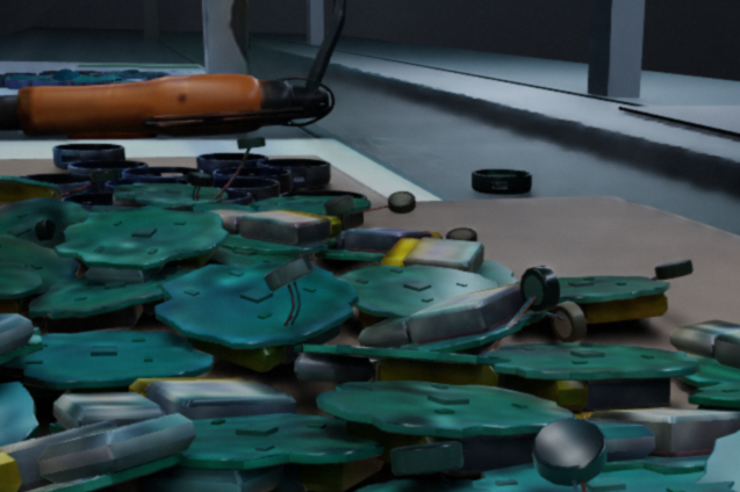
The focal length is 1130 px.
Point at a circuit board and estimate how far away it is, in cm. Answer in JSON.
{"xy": [129, 260], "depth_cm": 17.1}
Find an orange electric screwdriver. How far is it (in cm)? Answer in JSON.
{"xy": [123, 107], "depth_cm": 70.7}
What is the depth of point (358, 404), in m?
0.107
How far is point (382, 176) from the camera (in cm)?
54.2
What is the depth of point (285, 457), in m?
0.099
